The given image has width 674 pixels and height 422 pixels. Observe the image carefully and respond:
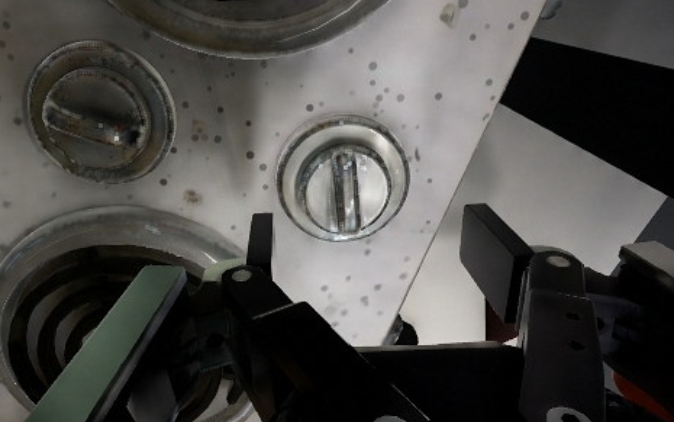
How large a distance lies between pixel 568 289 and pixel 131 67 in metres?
0.149

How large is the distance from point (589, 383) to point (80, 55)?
6.74 inches

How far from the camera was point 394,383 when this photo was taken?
8.8 cm

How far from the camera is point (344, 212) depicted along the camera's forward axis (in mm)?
182

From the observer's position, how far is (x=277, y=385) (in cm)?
9.8

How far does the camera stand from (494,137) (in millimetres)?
807

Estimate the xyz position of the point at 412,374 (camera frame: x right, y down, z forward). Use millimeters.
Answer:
(13, 29, 90)

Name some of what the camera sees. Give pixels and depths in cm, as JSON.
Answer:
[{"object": "stove knob", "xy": [347, 197], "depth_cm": 17.9}, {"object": "hob knob", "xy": [87, 131], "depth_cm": 15.8}]

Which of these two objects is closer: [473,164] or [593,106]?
[593,106]

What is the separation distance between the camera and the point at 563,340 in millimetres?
90

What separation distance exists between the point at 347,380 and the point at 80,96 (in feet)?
0.452

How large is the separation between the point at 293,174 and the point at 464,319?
850 millimetres

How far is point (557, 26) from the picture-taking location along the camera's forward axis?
2.430 ft

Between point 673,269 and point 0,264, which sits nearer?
point 673,269

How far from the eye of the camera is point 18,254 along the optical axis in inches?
7.32

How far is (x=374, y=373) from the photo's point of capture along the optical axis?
0.082 metres

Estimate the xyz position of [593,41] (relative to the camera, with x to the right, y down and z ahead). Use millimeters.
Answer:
(377, -252, 757)

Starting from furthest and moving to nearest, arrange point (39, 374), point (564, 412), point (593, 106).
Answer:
point (593, 106)
point (39, 374)
point (564, 412)
